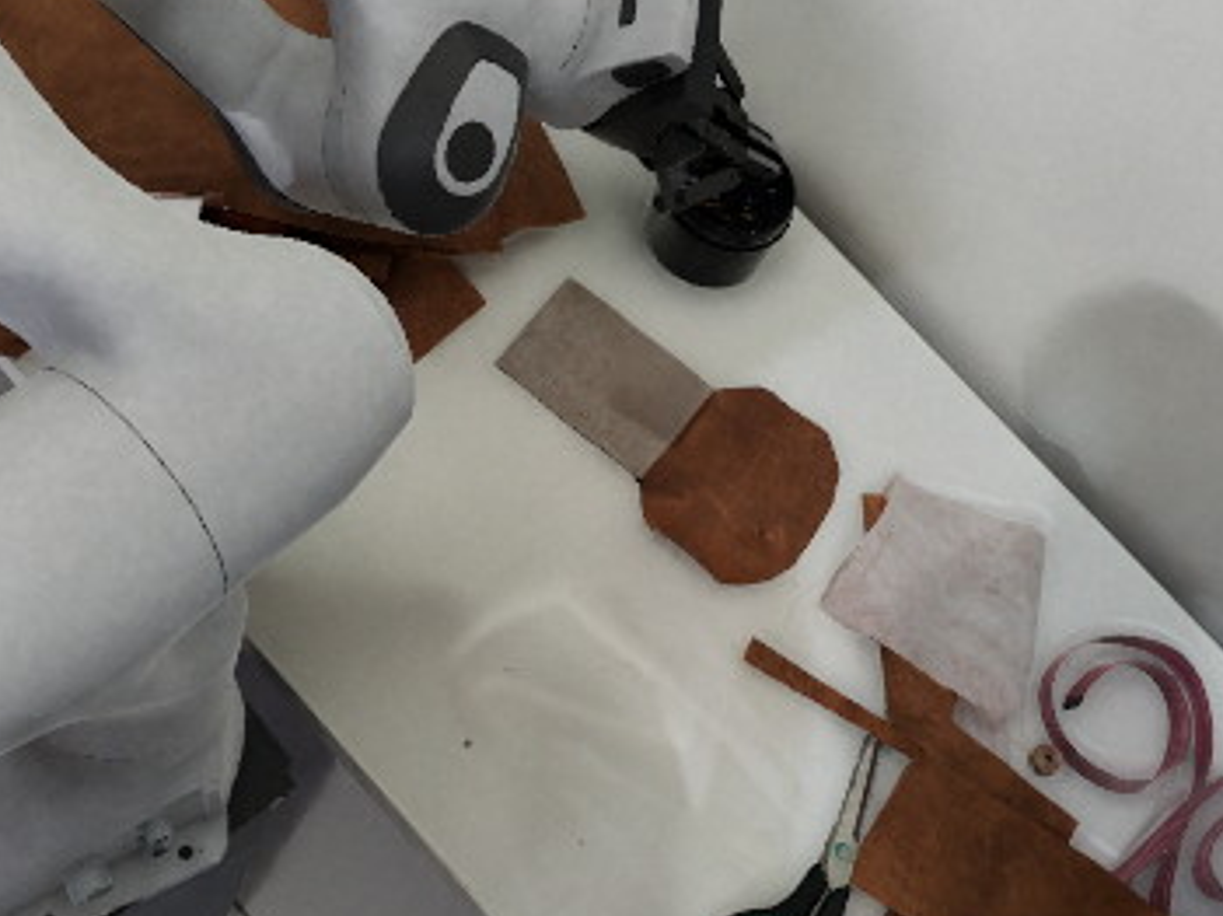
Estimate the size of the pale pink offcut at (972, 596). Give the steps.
True size ≈ 13.2 cm
Edges: (866, 532), (1037, 635)
Apparent size = √((1037 − 866)² + (635 − 532)²) = 200 px
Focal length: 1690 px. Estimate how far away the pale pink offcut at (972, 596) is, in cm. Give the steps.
Distance = focal length × true size ÷ apparent size = 1690 × 13.2 ÷ 200 = 111.5 cm
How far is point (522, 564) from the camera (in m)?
1.047
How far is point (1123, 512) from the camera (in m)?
1.143
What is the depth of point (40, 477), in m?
0.583
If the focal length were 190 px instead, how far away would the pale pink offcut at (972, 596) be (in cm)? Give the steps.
Distance = focal length × true size ÷ apparent size = 190 × 13.2 ÷ 200 = 12.5 cm
